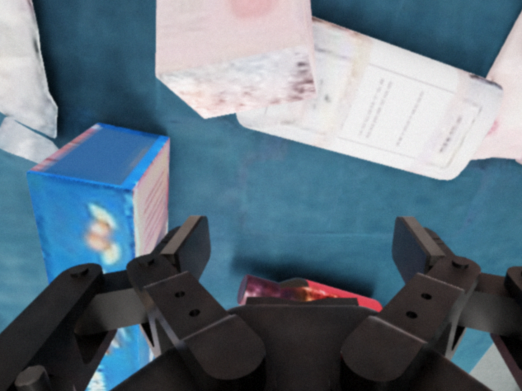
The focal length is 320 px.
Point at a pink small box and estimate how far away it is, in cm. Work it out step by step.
Pixel: (228, 22)
Opposite edges: (156, 4), (310, 4)
Size in pixels = 310 − 156 = 154 px
True size ≈ 7.0 cm
Depth = focal length × true size ÷ size in pixels = 320 × 7.0 ÷ 154 = 14.5 cm
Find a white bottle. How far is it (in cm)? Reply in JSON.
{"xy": [371, 101], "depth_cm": 21.6}
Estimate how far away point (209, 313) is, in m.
0.075
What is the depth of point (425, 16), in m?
0.226
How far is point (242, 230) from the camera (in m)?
0.303
